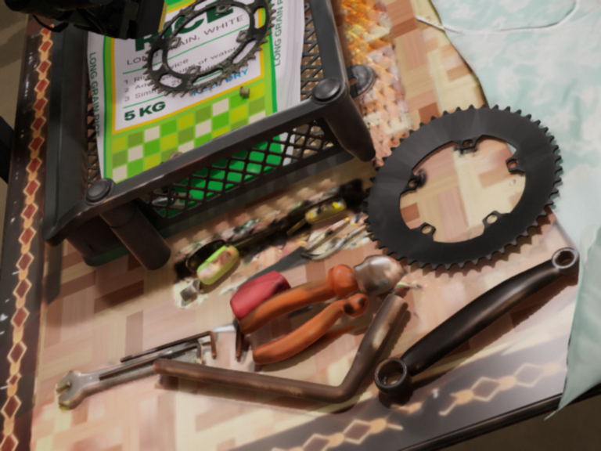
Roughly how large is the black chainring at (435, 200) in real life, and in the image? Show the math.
Actual span ≈ 18.1 cm
Edges: (368, 232), (552, 145)
Span in the image = √((552 − 368)² + (232 − 145)²) = 204 px
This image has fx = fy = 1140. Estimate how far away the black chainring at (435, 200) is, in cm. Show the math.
Distance from the camera = focal length × actual span / span in the image = 1140 × 18.1 / 204 = 101.1 cm
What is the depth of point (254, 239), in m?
1.098
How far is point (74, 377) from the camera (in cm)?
109.6
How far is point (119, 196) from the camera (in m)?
1.069
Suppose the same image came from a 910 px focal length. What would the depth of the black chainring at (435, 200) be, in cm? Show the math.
Distance from the camera = focal length × actual span / span in the image = 910 × 18.1 / 204 = 80.7 cm
